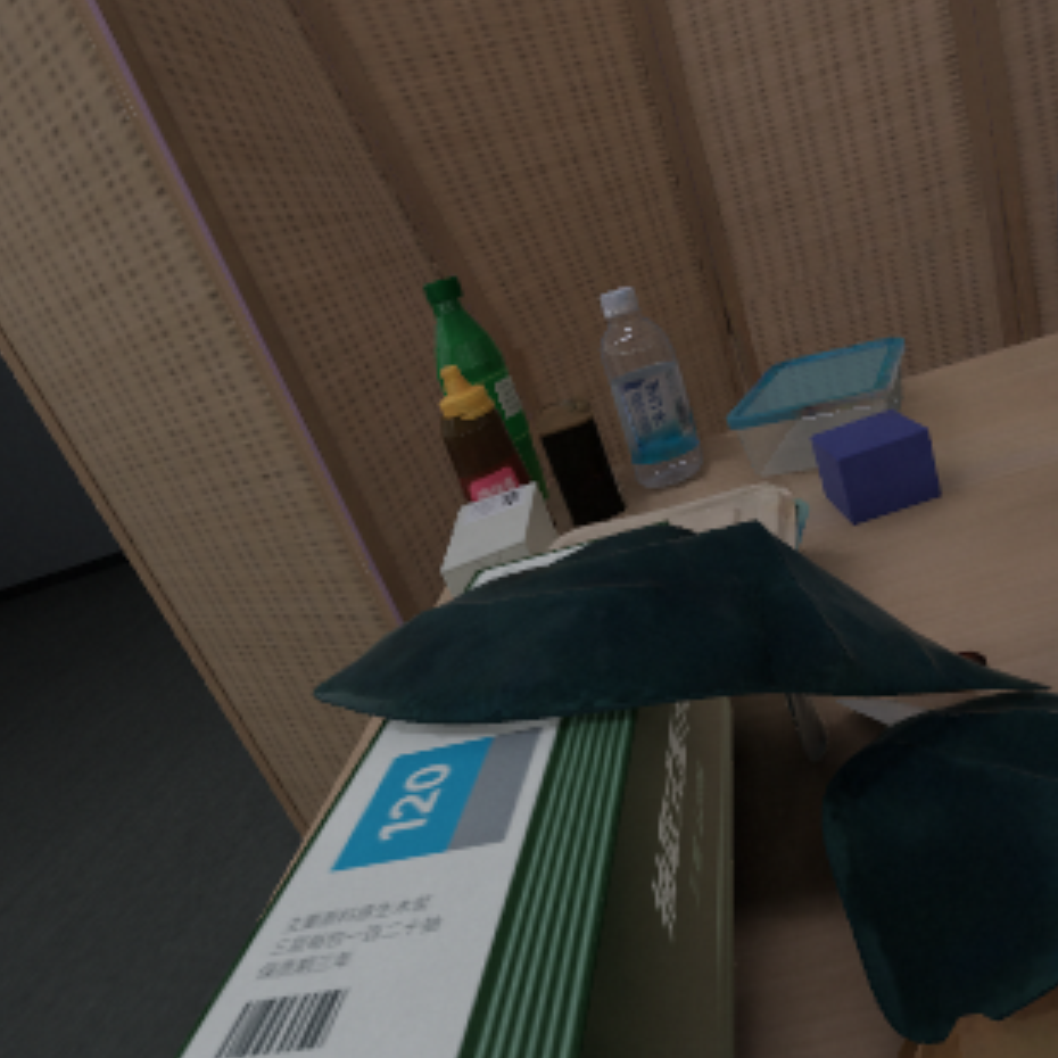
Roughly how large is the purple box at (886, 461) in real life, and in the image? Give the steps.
Physical span ≈ 7.1 cm
Opposite edges: (823, 483), (931, 447)
Apparent span = sqrt((931 - 823)^2 + (483 - 447)^2) = 114 px
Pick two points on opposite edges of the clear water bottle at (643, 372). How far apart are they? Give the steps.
Physical span ≈ 15.4 cm
Opposite edges: (622, 300), (675, 482)
Apparent span = sqrt((675 - 622)^2 + (482 - 300)^2) = 190 px
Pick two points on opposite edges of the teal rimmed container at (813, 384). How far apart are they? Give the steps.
Physical span ≈ 12.2 cm
Opposite edges: (740, 401), (897, 366)
Apparent span = sqrt((897 - 740)^2 + (401 - 366)^2) = 161 px
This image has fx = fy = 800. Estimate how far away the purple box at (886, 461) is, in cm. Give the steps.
Depth = focal length * physical span / apparent span = 800 * 7.1 / 114 = 49.8 cm
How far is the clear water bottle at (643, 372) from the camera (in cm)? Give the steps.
Depth = focal length * physical span / apparent span = 800 * 15.4 / 190 = 64.8 cm
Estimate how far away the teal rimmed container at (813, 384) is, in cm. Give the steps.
Depth = focal length * physical span / apparent span = 800 * 12.2 / 161 = 60.6 cm
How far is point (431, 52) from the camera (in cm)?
116.1
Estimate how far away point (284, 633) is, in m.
1.00
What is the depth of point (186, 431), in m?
0.89
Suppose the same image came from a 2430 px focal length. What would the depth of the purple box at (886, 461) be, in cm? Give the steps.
Depth = focal length * physical span / apparent span = 2430 * 7.1 / 114 = 151.3 cm
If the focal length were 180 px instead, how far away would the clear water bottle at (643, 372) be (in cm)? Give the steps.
Depth = focal length * physical span / apparent span = 180 * 15.4 / 190 = 14.6 cm
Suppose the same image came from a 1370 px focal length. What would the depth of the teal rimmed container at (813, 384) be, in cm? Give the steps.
Depth = focal length * physical span / apparent span = 1370 * 12.2 / 161 = 103.8 cm
